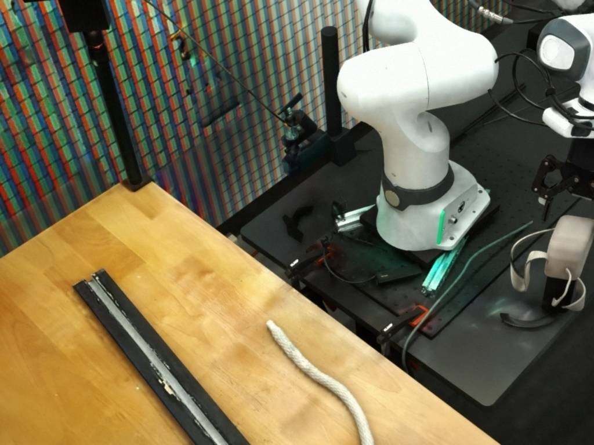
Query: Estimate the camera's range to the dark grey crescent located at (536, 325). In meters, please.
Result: Approximately 1.45 m.
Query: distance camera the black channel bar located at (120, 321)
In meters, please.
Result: Approximately 1.55 m.
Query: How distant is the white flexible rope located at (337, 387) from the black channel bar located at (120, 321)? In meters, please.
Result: Approximately 0.42 m.
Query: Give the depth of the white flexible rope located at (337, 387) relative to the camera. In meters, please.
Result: Approximately 1.40 m.
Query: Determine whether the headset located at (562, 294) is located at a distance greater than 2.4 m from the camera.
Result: No.
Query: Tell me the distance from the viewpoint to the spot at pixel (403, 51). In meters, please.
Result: Approximately 1.31 m.
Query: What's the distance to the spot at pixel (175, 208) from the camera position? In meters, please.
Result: Approximately 1.74 m.
